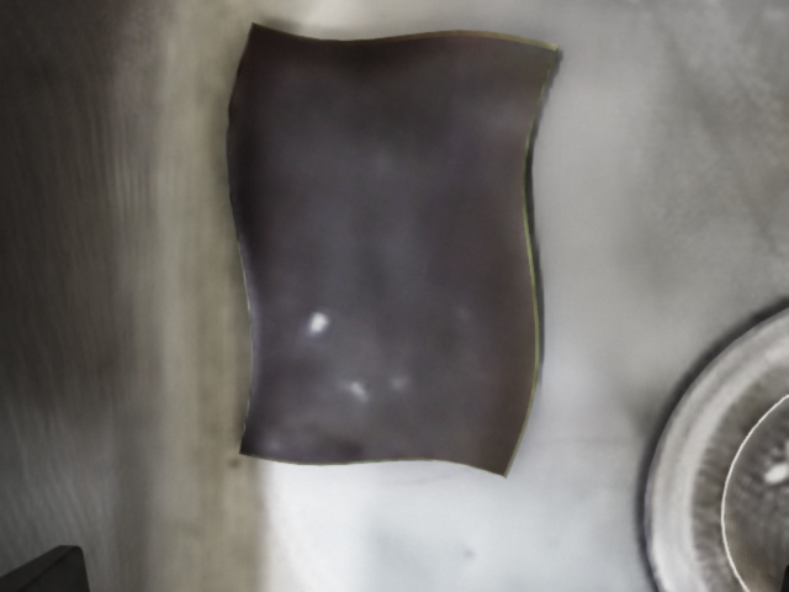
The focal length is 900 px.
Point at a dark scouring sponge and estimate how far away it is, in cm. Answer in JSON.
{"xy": [335, 139], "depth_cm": 20.9}
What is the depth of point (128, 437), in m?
0.214
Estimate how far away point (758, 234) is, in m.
0.217
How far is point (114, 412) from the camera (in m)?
0.208
